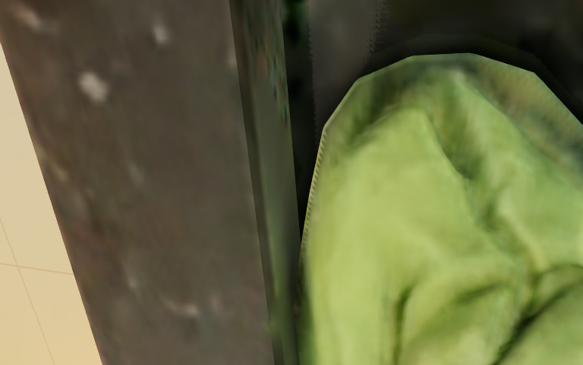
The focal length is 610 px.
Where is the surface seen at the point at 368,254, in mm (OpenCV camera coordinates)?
(14, 13, 114)

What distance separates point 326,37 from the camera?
0.104 meters

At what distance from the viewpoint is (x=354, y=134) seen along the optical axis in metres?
0.104

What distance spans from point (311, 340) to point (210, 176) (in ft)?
0.153

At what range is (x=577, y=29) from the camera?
9.1 centimetres

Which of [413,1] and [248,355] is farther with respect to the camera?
[248,355]

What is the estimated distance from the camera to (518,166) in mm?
99

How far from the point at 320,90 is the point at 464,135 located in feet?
0.086

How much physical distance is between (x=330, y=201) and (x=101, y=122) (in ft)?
0.140

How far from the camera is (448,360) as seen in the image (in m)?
0.120

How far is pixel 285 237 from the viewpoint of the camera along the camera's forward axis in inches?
4.62

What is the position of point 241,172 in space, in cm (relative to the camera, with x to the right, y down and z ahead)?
(-0.8, -0.2, 10.2)

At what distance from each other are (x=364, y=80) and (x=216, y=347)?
6.3 cm

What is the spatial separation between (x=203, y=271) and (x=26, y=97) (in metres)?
0.045

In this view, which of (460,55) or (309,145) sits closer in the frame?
(460,55)

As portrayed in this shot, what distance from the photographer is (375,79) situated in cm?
9.8

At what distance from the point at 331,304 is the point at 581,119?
58mm

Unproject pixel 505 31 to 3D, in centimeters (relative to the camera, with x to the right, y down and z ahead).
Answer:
(3.3, -2.3, 9.4)

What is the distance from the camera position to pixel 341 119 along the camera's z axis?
0.103m

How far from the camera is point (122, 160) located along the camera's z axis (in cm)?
10.9

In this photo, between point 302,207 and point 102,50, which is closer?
point 102,50
